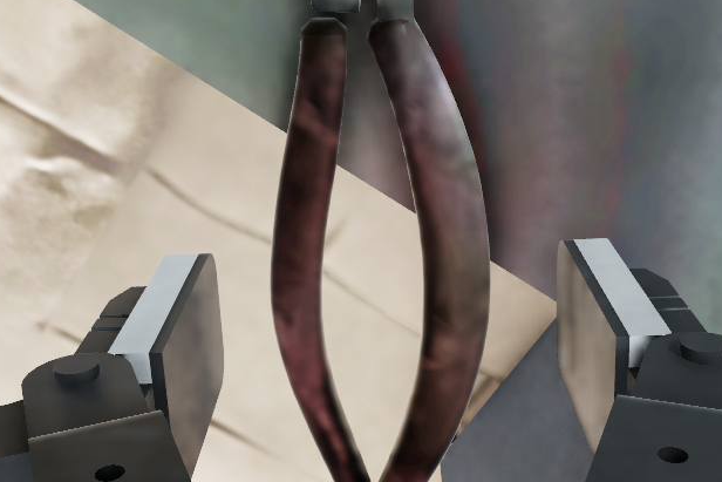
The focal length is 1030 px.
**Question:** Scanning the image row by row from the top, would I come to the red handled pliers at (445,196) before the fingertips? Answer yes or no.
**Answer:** Yes.

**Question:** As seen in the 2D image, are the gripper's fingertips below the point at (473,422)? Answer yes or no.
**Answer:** No.

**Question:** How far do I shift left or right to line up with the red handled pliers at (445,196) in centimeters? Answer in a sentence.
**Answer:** The sideways correction needed to align the end effector with the red handled pliers at (445,196) is 1.0 cm right.

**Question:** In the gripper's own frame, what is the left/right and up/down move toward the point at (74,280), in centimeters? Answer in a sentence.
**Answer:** The sideways and vertical offset from the gripper's axis to the point at (74,280) is 15.9 cm left and 13.9 cm down.

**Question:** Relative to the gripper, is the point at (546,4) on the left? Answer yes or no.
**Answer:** no

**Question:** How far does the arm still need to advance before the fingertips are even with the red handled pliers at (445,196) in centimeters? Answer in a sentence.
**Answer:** Projected onto the approach axis, the distance from the fingertips to the red handled pliers at (445,196) comes to 1.9 cm.

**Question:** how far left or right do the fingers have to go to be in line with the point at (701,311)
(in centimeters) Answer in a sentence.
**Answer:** The lateral move that lines the hand up with the point at (701,311) is 5.8 cm right.

